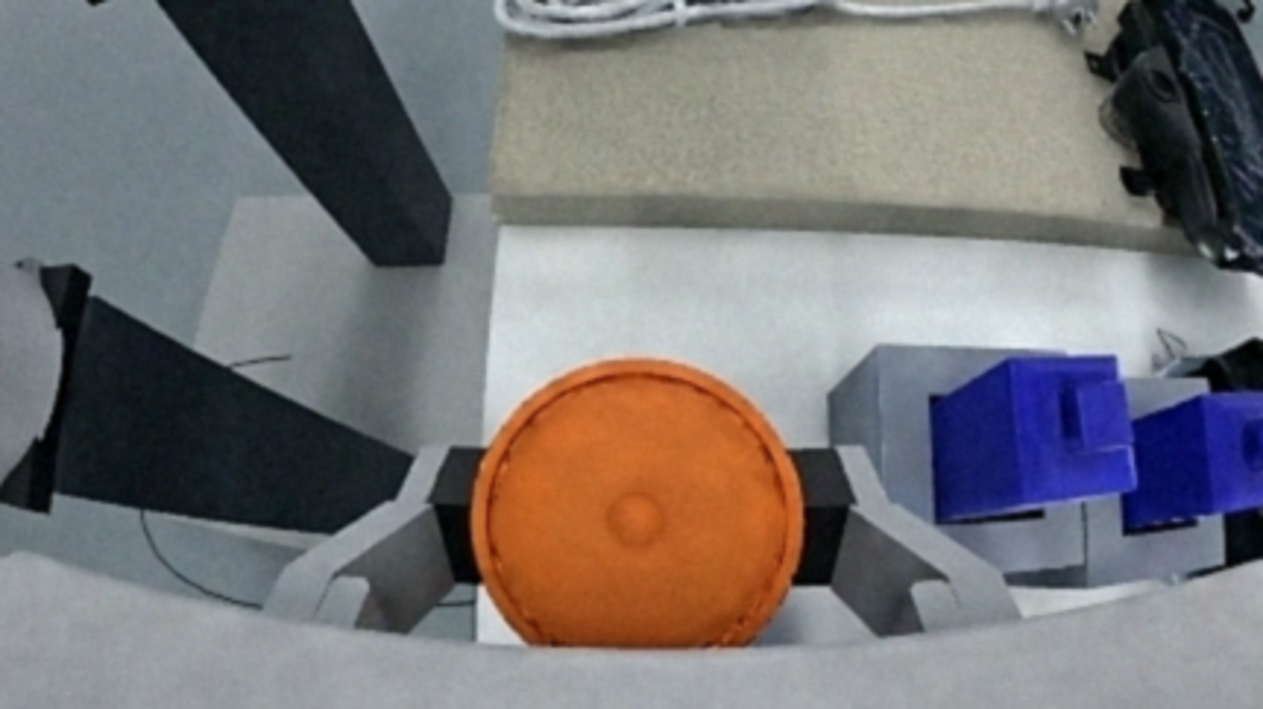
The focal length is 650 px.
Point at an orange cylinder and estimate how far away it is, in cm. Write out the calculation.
Pixel: (625, 470)
Opposite edges: (472, 503), (802, 503)
Apparent size = 802 − 472 = 330 px
Physical size ≈ 4.6 cm
Depth = focal length × physical size ÷ apparent size = 650 × 4.6 ÷ 330 = 9.1 cm
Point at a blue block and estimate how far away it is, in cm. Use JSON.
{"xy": [1053, 437], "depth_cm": 16.2}
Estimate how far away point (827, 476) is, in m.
0.096
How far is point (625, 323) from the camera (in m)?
0.327
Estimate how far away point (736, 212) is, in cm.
32.4
